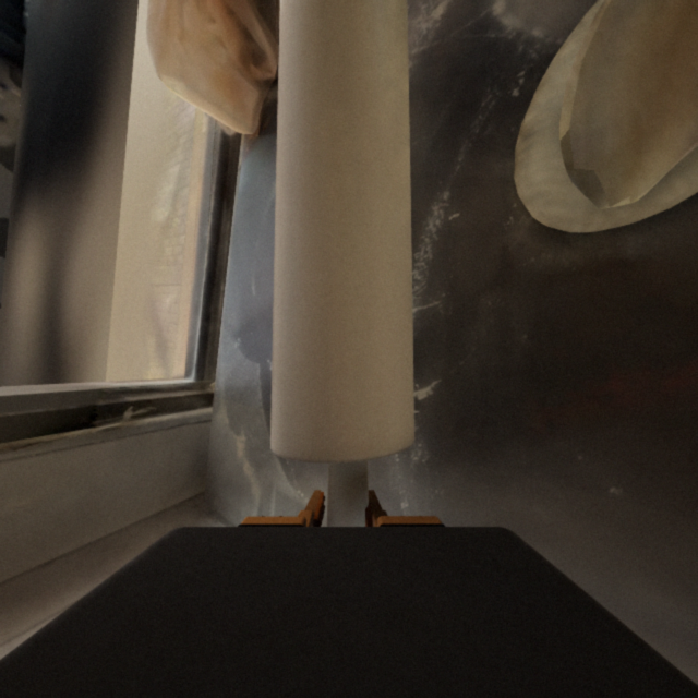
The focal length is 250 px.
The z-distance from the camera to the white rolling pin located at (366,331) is 129 mm.
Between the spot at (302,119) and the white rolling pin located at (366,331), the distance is 121 mm.
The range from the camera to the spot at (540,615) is 57 mm.
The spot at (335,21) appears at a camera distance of 136 mm.
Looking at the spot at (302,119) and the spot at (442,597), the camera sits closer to the spot at (442,597).
